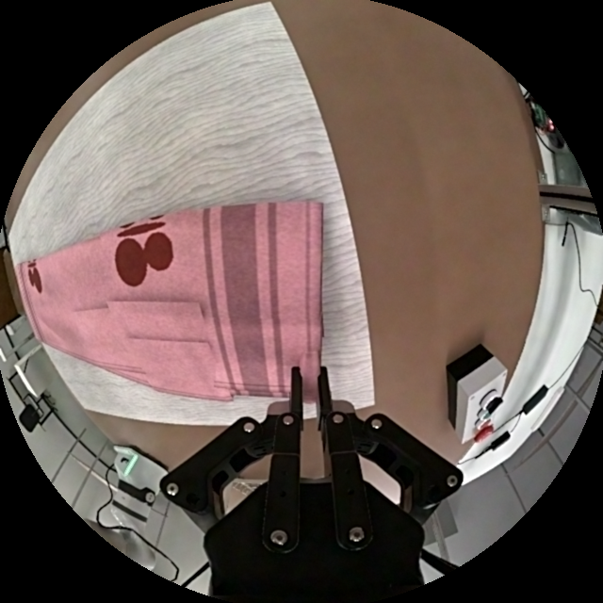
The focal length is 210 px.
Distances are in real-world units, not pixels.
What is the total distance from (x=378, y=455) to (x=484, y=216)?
10.34 inches

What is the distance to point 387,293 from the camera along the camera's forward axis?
0.678 feet

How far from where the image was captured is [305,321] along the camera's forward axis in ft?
0.403

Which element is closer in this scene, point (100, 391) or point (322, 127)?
point (322, 127)

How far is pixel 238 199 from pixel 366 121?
0.491ft

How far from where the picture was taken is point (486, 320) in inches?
8.69

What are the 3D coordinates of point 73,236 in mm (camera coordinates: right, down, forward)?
(-210, -60, 107)

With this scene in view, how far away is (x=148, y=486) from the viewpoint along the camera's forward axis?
1.058ft

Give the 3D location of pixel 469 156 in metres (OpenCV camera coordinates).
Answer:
(0.186, -0.160, 0.143)

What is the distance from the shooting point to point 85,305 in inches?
4.85

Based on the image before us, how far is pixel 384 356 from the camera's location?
0.779ft

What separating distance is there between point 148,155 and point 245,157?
72 mm

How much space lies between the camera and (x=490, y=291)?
0.204 m

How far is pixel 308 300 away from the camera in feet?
0.391

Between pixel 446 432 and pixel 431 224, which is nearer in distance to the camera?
pixel 431 224

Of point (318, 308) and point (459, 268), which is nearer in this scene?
point (318, 308)

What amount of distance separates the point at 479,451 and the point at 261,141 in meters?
0.984
